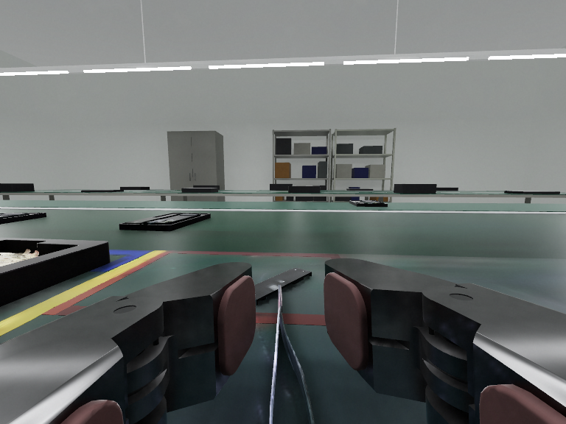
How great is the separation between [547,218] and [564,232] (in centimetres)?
25.0

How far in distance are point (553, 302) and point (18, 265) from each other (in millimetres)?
435

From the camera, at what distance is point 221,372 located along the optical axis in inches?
2.93

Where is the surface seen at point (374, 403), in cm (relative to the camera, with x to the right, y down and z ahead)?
(3.9, 8.2, 9.7)

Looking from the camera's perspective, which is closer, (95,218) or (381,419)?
(381,419)

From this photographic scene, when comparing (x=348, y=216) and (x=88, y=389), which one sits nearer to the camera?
(x=88, y=389)

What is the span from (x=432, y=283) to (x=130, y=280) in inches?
9.81

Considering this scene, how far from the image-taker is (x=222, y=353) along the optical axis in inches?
2.88

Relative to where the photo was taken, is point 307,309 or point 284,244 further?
point 284,244

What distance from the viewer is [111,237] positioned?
0.42 m

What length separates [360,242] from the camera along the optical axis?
1.253 feet

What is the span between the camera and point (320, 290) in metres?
0.20

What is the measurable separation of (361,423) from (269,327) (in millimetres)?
72

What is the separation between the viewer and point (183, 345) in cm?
6.8

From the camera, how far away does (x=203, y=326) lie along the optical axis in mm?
70

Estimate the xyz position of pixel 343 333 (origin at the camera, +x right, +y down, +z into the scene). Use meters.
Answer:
(0.023, 0.046, 0.086)

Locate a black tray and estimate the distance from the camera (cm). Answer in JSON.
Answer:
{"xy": [67, 265], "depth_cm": 21.8}

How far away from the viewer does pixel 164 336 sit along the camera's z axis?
67 millimetres

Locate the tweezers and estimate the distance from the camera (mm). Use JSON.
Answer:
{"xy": [311, 421], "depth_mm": 83}
